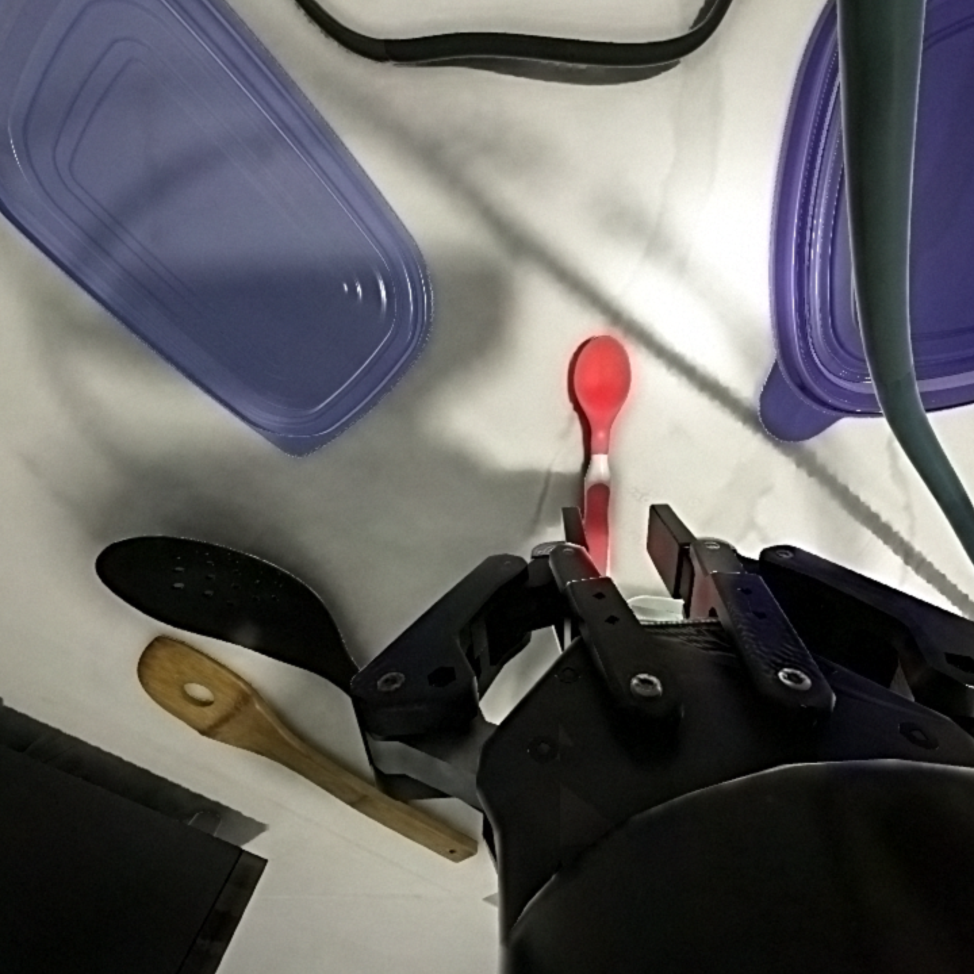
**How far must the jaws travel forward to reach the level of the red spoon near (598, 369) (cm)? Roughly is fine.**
4 cm

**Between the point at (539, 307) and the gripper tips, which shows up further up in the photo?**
the point at (539, 307)

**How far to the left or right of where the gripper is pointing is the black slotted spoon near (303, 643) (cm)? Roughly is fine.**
left: 17 cm

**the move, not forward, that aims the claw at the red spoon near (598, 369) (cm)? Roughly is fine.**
left: 0 cm, up: 6 cm

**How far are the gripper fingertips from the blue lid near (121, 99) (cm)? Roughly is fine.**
23 cm

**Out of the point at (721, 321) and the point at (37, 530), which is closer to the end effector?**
the point at (721, 321)

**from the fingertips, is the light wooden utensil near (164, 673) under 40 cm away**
yes

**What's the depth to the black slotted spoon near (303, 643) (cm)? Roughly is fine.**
24 cm

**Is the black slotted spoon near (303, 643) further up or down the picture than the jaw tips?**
down

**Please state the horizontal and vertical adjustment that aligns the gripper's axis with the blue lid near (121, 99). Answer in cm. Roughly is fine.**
left: 17 cm, up: 15 cm

